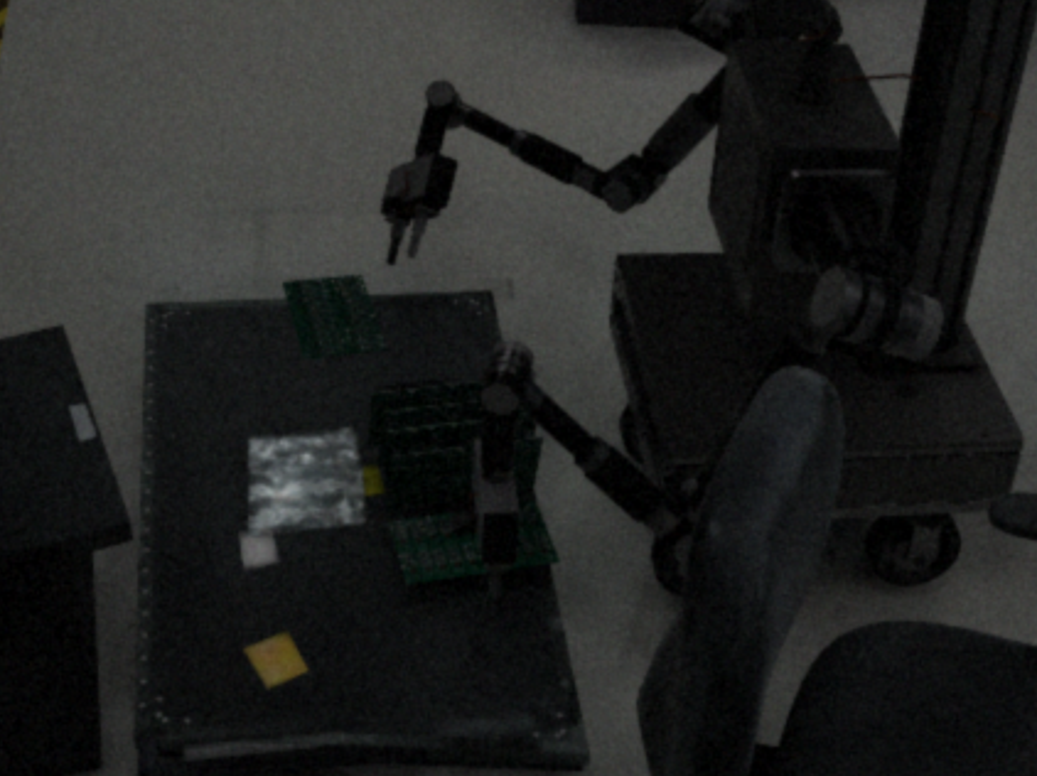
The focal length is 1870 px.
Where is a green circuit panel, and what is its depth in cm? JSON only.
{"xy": [453, 472], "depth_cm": 271.0}
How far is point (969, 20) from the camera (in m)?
2.50
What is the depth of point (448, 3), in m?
4.42
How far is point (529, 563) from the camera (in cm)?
266.9
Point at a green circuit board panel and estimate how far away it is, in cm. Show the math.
Position in the image: (323, 330)
Opposite edges: (292, 320), (373, 312)
Apparent size = √((373 - 292)² + (320 - 312)²) = 81 px
True size ≈ 13.3 cm
Distance from the camera = focal length · true size / apparent size = 1870 · 13.3 / 81 = 307.0 cm
